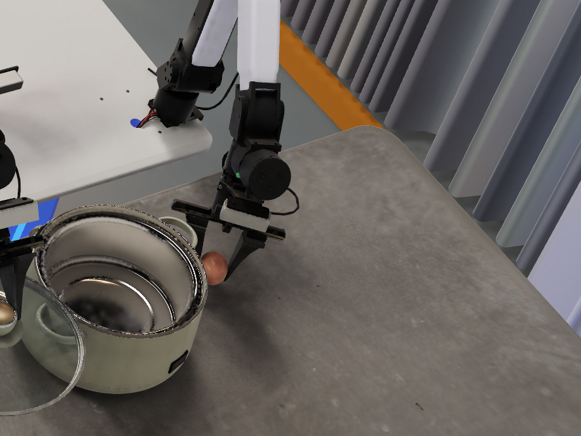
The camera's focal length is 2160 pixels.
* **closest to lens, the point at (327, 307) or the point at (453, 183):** point at (327, 307)
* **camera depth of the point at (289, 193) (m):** 3.28
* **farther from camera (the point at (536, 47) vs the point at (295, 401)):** point at (536, 47)
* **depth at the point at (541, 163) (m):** 4.31
